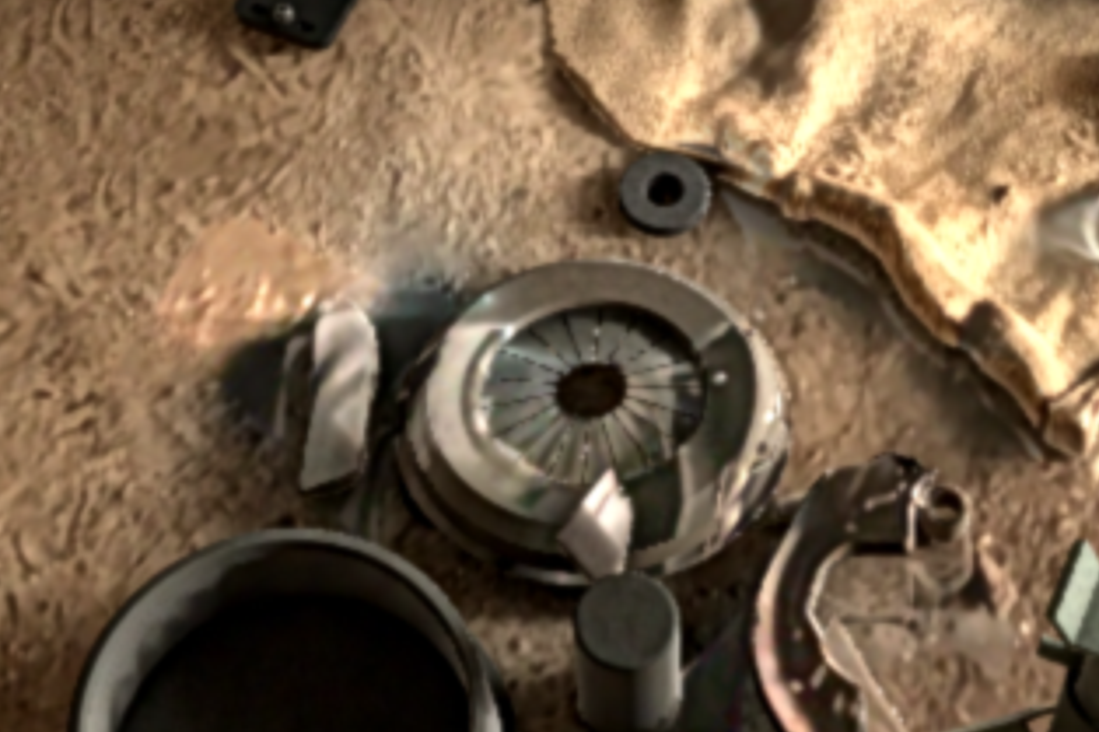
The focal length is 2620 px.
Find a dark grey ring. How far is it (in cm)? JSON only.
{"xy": [691, 183], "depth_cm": 163.2}
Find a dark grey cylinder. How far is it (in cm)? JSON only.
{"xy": [642, 712], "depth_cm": 140.7}
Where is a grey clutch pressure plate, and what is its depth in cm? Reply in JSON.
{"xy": [708, 358], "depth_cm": 152.9}
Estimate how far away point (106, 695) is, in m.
1.421
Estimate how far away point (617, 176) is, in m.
1.652
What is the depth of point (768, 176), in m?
1.624
